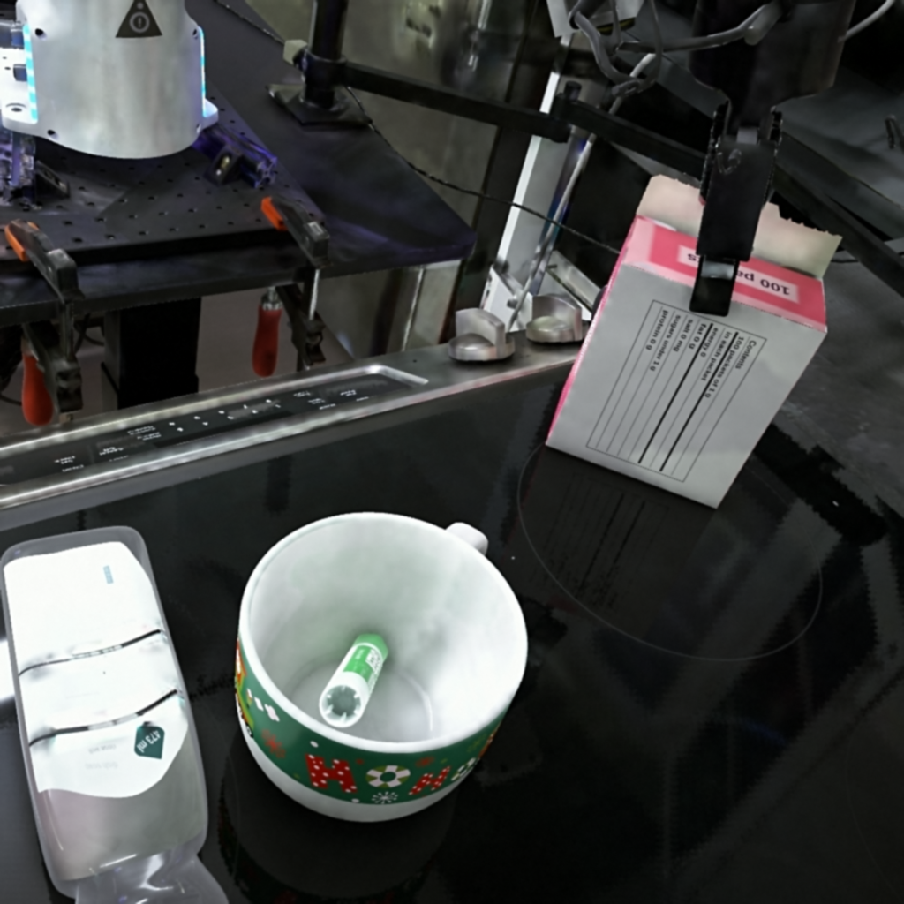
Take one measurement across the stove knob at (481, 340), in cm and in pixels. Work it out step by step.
Actual size ~ 4.3 cm
Endpoints: (481, 308), (481, 361)
Apparent size = 361 - 308 = 53 px
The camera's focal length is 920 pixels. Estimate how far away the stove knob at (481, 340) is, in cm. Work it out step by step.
Distance from the camera = focal length * actual size / apparent size = 920 * 4.3 / 53 = 74.6 cm
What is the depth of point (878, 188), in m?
1.152
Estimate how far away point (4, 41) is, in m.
0.784
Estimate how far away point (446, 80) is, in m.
1.561
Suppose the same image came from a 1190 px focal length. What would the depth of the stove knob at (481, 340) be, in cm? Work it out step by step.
Distance from the camera = focal length * actual size / apparent size = 1190 * 4.3 / 53 = 96.5 cm
